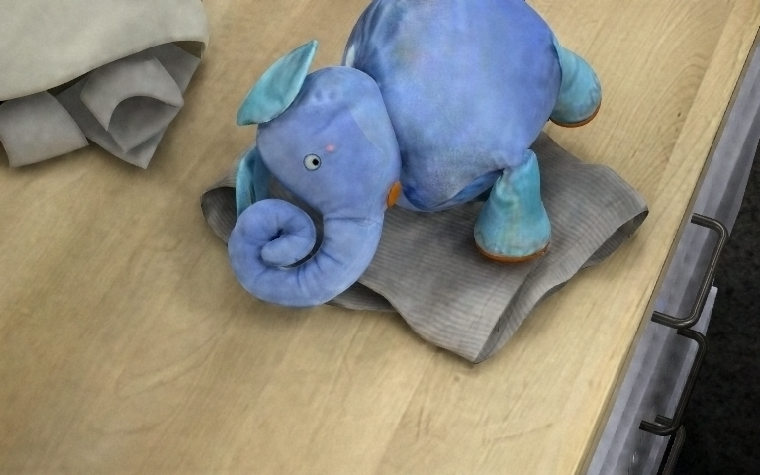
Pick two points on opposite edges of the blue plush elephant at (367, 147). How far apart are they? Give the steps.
Real span ≈ 24.9 cm
Edges: (235, 176), (601, 97)
Span in pixels = √((601 − 235)² + (176 − 97)²) = 374 px
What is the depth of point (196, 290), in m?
0.898
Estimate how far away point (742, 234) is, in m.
2.010
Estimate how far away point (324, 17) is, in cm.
105.6
